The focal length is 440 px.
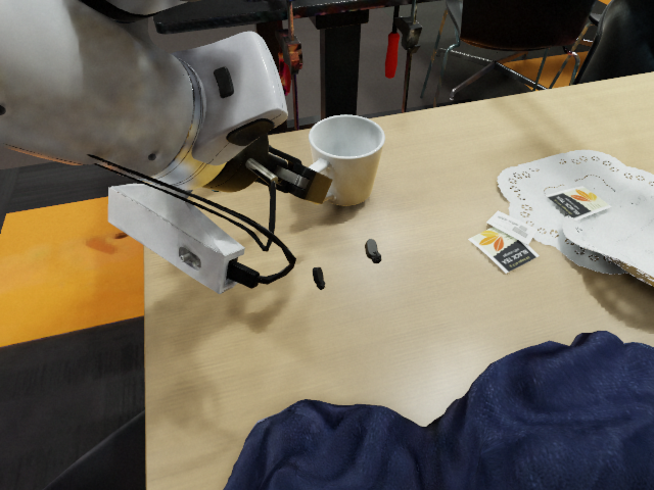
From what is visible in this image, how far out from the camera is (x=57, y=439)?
1.102 metres

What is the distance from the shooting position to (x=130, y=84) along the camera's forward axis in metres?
0.237

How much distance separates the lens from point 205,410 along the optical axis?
0.406 meters

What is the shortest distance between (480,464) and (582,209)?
386 mm

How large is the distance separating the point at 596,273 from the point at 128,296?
1.300 m

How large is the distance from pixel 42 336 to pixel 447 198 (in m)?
1.265

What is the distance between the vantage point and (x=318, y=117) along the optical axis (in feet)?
6.175

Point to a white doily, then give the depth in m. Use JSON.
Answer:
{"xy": [543, 215], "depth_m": 0.577}

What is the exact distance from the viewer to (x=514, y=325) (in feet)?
1.529

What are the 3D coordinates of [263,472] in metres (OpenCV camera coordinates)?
(-0.051, 0.180, 0.350)

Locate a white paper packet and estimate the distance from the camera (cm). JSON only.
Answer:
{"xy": [510, 224], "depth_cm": 55.9}

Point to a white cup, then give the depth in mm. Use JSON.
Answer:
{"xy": [331, 137], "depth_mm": 596}

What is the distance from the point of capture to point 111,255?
4.972ft

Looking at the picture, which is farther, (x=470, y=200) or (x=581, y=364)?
(x=470, y=200)

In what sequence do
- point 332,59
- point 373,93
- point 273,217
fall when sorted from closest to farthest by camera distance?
1. point 273,217
2. point 332,59
3. point 373,93

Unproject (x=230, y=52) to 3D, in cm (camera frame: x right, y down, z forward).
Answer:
(-6.4, -12.8, 29.4)

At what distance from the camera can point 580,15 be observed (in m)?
1.481

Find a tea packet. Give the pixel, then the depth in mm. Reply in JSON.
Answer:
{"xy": [507, 249], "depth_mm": 533}

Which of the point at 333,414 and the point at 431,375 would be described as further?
the point at 431,375

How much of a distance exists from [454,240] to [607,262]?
0.582 feet

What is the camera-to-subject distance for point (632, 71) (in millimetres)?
1091
